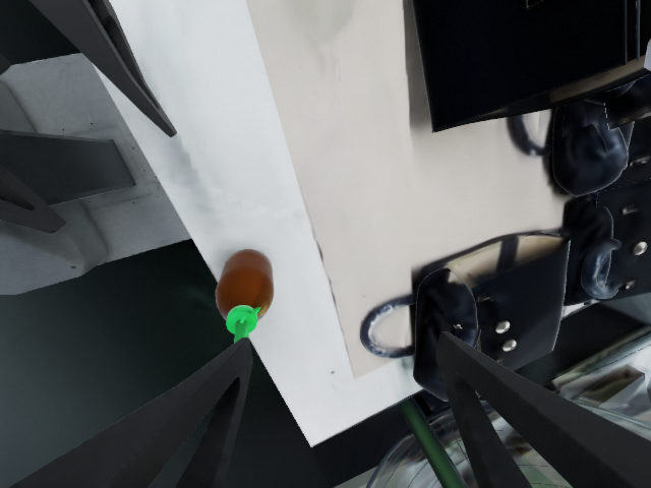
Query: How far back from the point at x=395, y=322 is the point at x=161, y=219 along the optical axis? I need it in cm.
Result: 32.5cm
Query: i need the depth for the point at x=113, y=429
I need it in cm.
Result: 5.5cm
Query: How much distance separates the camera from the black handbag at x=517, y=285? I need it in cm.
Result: 38.8cm
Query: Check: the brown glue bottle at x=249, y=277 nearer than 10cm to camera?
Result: no
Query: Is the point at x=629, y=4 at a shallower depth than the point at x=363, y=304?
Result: yes
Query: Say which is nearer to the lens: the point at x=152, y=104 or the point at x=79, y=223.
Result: the point at x=152, y=104
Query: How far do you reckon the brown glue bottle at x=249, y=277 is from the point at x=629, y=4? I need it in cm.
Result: 33.8cm
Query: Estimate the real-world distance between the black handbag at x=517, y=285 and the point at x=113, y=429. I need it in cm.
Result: 47.7cm
